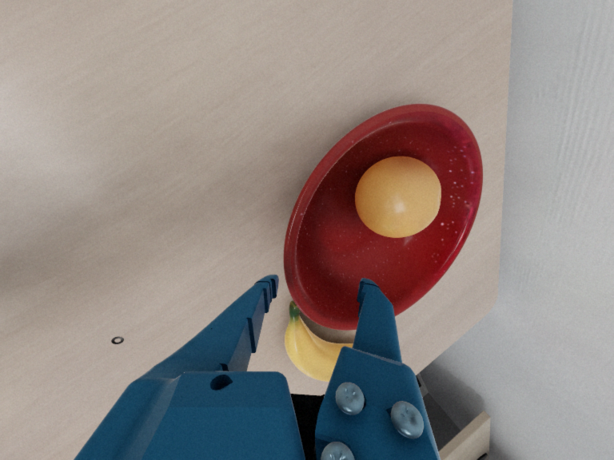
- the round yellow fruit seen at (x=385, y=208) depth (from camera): 14.8 centimeters
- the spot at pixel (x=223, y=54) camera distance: 12.2 centimeters
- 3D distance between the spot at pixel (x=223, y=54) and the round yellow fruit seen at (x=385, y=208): 12.8 centimeters
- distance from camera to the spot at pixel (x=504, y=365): 65.2 centimeters
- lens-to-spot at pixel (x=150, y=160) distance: 12.8 centimeters
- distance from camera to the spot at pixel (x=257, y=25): 12.3 centimeters
